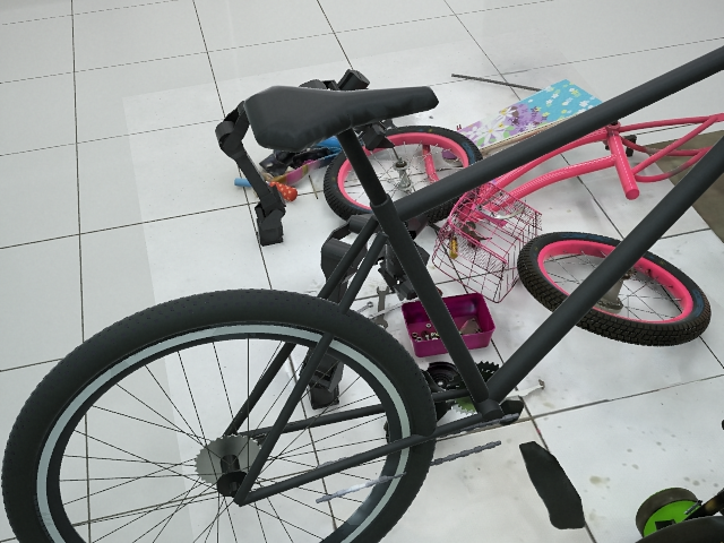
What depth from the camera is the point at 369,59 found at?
3.343 metres

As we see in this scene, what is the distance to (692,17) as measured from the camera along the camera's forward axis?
3.502 metres

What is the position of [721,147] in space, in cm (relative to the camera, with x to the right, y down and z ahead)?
(60.9, -21.0, 154.0)

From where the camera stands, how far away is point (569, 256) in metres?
2.473

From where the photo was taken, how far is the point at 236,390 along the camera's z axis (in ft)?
7.054

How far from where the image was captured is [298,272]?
2.463 metres

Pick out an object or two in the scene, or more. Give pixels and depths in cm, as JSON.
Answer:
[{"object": "pink wire basket", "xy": [494, 220], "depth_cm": 234.9}]

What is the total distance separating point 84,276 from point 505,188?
1.237 metres

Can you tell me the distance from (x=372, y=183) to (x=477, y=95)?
6.214 ft

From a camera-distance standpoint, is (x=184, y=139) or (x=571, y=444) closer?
(x=571, y=444)

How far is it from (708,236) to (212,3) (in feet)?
7.348

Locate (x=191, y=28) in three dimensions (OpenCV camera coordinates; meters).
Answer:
(-0.671, -0.956, 3.581)

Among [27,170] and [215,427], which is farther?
[27,170]

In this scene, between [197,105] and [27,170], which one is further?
[197,105]

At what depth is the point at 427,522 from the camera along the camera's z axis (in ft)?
6.113

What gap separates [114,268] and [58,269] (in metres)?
0.157

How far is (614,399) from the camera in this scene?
208.8 centimetres

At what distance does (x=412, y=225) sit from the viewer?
7.040ft
